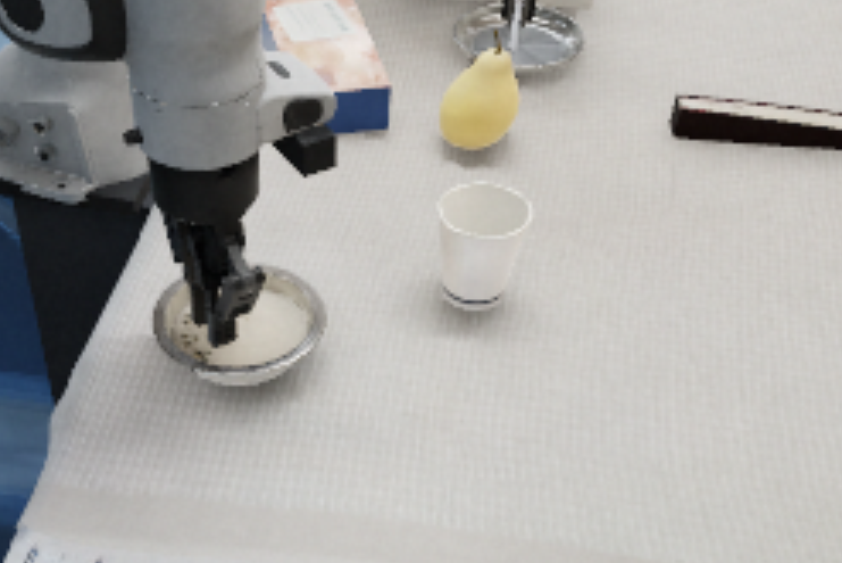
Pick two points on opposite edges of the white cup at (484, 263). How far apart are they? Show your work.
Physical size ≈ 10.5 cm
Edge pixels: (484, 181), (484, 310)
Apparent size = 310 - 181 = 129 px
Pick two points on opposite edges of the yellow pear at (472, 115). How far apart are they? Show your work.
Physical size ≈ 8.6 cm
Edge pixels: (450, 142), (511, 70)
Apparent size = √((511 - 450)² + (142 - 70)²) = 94 px
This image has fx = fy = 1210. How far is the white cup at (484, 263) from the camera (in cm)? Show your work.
Distance from the camera = focal length × physical size / apparent size = 1210 × 10.5 / 129 = 98.5 cm
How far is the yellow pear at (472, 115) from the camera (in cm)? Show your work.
Distance from the camera = focal length × physical size / apparent size = 1210 × 8.6 / 94 = 110.7 cm
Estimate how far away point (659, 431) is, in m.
0.909
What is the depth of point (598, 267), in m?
1.047
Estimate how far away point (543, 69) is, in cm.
126.2
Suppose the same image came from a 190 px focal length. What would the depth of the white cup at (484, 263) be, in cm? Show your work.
Distance from the camera = focal length × physical size / apparent size = 190 × 10.5 / 129 = 15.5 cm
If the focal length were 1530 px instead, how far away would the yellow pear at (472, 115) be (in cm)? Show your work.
Distance from the camera = focal length × physical size / apparent size = 1530 × 8.6 / 94 = 140.0 cm
